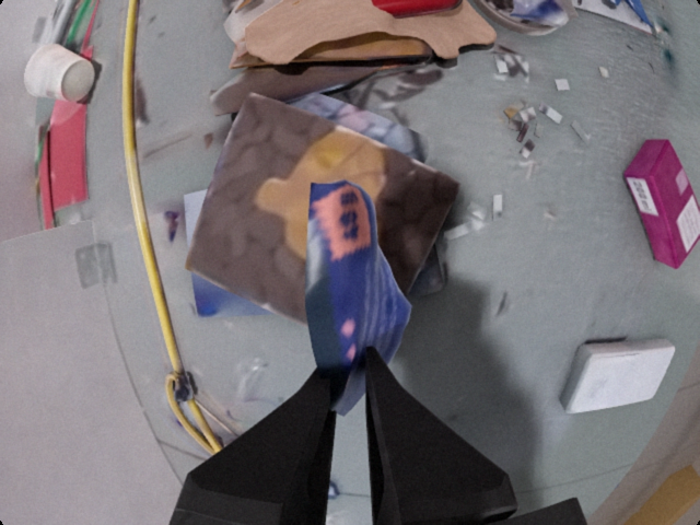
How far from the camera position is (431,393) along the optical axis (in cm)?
24.9

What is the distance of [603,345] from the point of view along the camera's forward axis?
7.93 inches

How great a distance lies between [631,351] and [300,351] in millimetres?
318

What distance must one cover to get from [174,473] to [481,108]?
2.306ft

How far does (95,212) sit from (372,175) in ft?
1.089

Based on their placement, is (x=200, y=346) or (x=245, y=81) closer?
(x=245, y=81)

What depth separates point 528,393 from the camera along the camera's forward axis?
0.234 meters

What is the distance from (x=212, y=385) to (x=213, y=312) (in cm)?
10.2

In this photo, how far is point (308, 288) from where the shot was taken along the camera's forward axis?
0.078m

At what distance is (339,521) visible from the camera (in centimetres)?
34.6

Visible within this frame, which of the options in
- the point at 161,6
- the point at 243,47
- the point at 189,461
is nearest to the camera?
the point at 243,47

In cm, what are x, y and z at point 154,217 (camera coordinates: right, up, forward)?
(-19.4, 4.5, 25.1)

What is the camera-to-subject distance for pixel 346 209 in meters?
0.077

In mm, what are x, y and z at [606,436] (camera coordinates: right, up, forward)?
(325, -221, 233)

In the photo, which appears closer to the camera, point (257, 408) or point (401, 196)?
point (401, 196)

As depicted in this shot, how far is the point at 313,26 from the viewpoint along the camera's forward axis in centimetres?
15.1

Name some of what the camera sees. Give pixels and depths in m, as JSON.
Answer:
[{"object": "blue bag", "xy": [353, 288], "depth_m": 0.083}, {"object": "white box", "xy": [639, 372], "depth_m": 0.183}, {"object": "tan leather sheet", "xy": [299, 32], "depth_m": 0.154}, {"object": "white cup", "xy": [68, 77], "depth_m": 0.179}, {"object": "magenta box", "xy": [668, 181], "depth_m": 0.129}, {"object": "red sheet", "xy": [67, 141], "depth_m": 0.249}]

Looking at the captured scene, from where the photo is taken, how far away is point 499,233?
0.203 metres
